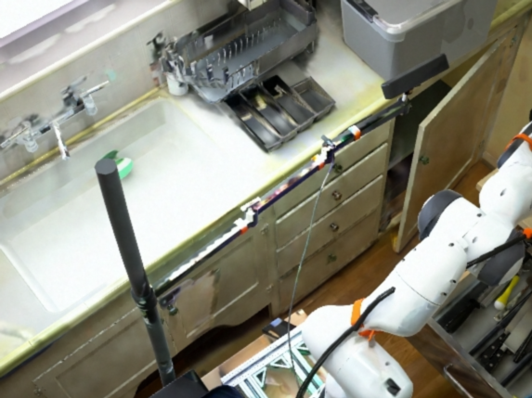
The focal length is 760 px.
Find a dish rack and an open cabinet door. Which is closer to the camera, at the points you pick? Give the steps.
Dish rack: pixel (274, 40), depth ≈ 230.8 cm
Open cabinet door: pixel (441, 160), depth ≈ 270.8 cm
Depths: 230.8 < 270.8
Closer to the camera: dish rack
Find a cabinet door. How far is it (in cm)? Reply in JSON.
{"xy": [88, 368], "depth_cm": 210.4}
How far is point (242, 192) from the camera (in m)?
2.039
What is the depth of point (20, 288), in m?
1.892
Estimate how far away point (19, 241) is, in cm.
216.4
